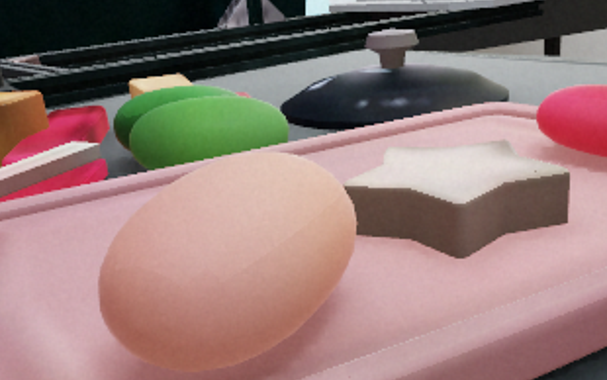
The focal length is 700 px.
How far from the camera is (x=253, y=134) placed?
253 millimetres

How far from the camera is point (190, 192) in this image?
0.366 feet

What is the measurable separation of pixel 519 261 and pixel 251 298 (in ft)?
0.23

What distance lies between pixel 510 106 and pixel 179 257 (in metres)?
0.21

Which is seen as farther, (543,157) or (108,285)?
(543,157)

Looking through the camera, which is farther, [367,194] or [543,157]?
[543,157]

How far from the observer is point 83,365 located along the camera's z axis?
12.5cm

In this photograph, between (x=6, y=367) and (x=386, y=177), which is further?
(x=386, y=177)

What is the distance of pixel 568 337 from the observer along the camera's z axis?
0.397ft

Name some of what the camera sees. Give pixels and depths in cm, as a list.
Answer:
- peach egg (198,253): 10.1 cm
- white star (435,185): 16.0 cm

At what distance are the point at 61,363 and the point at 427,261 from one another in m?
0.08

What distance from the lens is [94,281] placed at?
6.33 inches

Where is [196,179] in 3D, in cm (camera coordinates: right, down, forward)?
(-1.8, -0.2, 11.7)

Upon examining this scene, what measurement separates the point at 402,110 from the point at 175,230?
230mm

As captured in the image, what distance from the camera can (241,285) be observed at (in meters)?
0.10

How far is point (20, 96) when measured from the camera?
12.30 inches

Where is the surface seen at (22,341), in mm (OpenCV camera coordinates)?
(-54, 29, 136)

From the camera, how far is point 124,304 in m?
0.10
